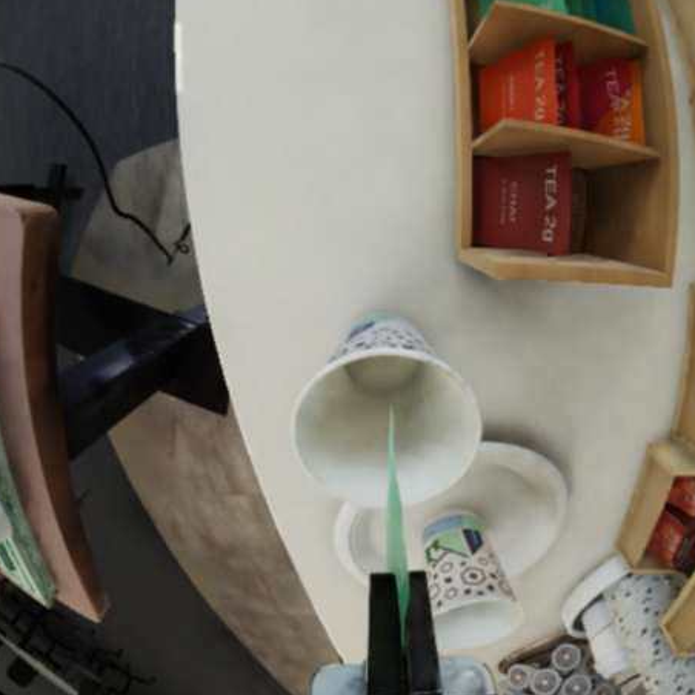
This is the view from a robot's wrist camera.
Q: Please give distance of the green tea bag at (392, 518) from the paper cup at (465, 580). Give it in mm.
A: 201 millimetres
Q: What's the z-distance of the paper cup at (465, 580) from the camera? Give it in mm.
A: 229 millimetres
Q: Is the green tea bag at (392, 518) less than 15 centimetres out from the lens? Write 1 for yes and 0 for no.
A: 1
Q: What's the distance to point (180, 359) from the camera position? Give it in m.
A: 0.73 metres
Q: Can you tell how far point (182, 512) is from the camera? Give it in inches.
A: 61 inches
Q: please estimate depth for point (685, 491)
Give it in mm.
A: 242 millimetres
